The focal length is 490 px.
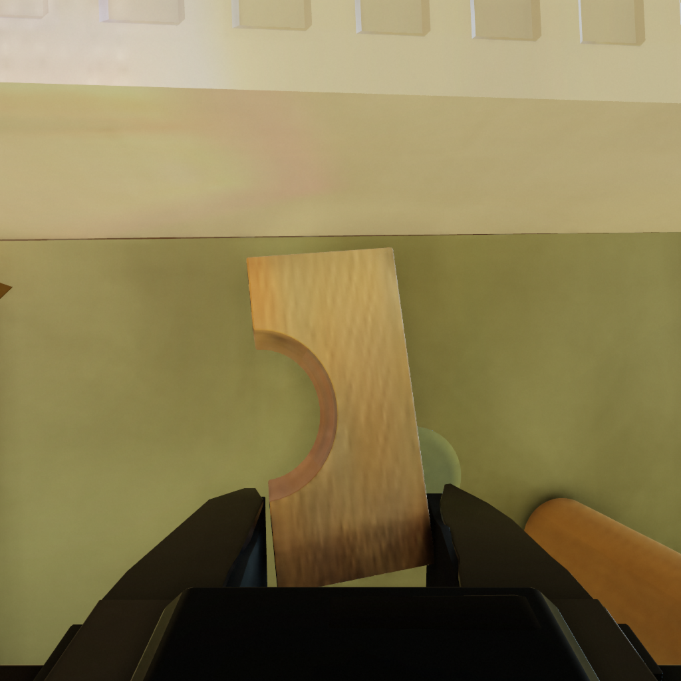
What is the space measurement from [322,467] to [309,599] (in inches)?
2.18

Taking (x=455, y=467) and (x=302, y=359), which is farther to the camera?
(x=455, y=467)

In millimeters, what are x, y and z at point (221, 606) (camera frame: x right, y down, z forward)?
(-8, 18, 33)

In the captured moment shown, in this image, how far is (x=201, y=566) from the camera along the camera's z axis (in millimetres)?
72

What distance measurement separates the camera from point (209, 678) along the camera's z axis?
2.8cm

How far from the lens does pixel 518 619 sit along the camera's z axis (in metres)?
0.03

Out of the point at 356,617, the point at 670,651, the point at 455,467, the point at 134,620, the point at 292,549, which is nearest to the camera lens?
the point at 356,617

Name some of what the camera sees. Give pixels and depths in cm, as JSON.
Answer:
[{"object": "wooden arch", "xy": [339, 511], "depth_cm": 8.8}]

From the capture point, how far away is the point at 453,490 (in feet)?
0.33

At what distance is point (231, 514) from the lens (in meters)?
0.09

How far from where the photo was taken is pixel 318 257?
0.10m

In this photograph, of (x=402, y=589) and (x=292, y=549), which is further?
(x=292, y=549)

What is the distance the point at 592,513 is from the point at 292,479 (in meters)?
0.11

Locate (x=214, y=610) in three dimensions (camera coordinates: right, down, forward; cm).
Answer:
(-0.8, 1.8, 3.3)

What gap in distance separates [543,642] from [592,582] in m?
0.13

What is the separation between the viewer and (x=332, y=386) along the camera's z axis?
0.300ft

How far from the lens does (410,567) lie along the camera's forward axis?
3.48 inches
